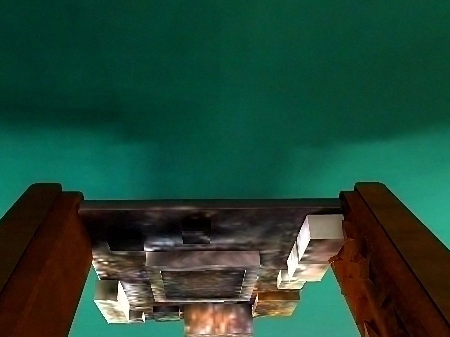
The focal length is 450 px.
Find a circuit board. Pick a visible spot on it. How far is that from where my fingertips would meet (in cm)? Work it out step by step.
Where the fingertips would meet: at (208, 225), depth ≈ 6.7 cm
Circuit board: at (252, 239), depth ≈ 6.8 cm
Forward = object depth − fingertip depth = 6.8 − 6.7 = 0.1 cm
Right of the fingertips ≈ 0.7 cm
Down from the fingertips ≈ 0.2 cm
Total distance = √(forward² + right² + down²) = √(0.1² + 0.7² + 0.2²) = 0.7 cm
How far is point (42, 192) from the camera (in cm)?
6.1
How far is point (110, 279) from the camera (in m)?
0.082
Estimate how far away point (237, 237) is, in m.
0.068
